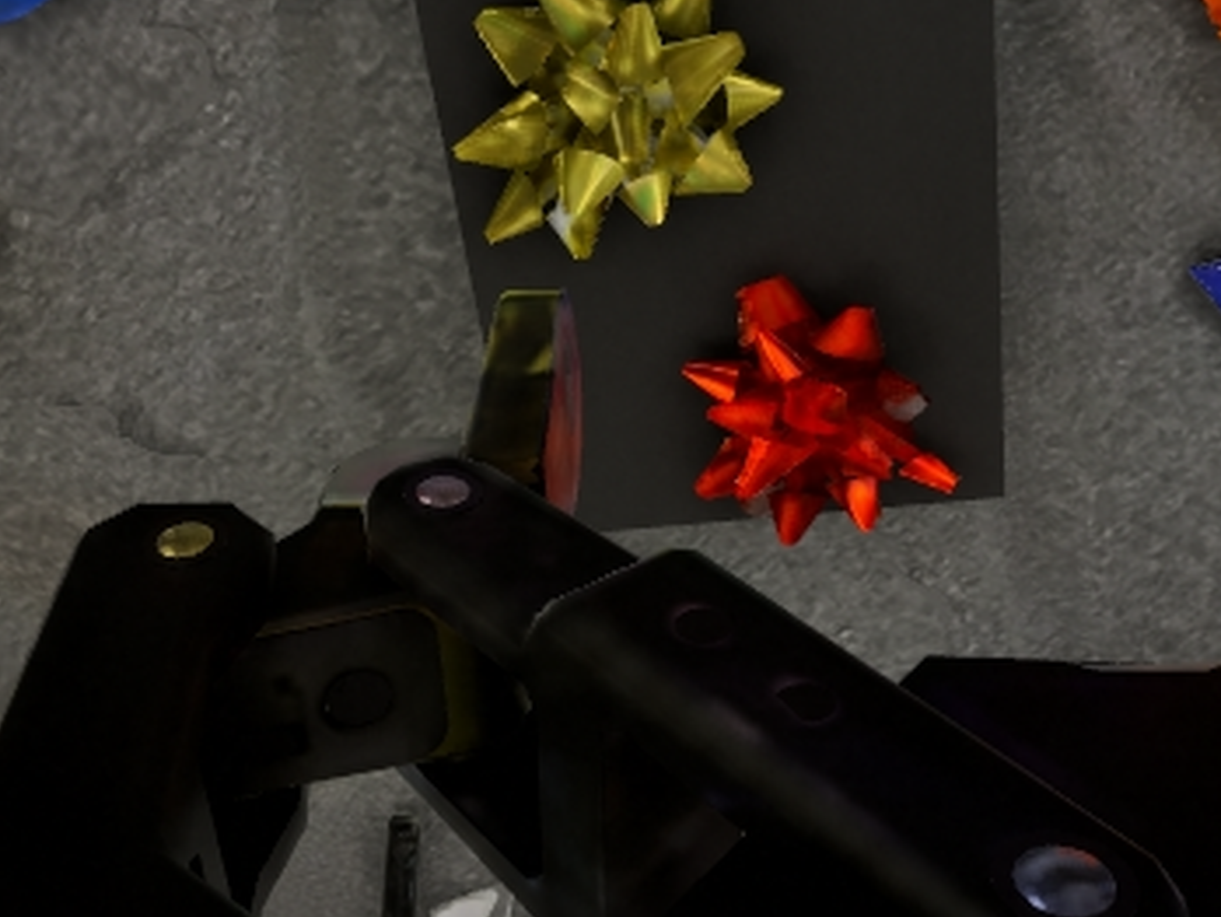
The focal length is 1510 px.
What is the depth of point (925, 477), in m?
0.39
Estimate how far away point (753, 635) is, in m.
0.09
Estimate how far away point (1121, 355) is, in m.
0.44
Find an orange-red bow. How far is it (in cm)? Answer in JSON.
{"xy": [834, 428], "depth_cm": 37.2}
